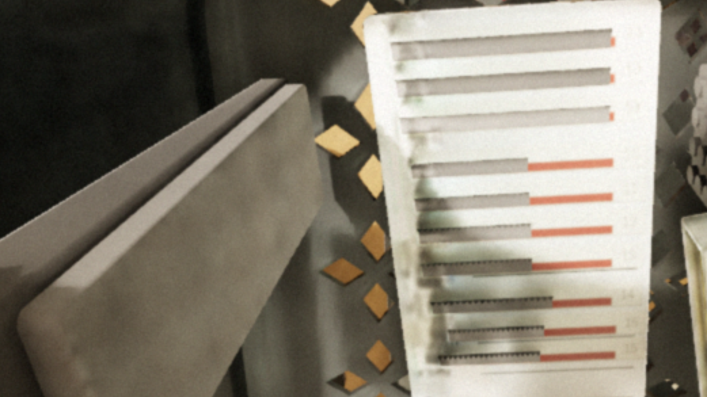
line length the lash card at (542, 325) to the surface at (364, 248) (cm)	4.0
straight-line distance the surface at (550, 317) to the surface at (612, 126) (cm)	4.3
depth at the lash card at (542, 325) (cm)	12.7
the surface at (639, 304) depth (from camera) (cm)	12.3
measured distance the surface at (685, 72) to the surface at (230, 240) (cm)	8.3
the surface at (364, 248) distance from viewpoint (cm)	13.2
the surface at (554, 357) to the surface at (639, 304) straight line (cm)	2.2
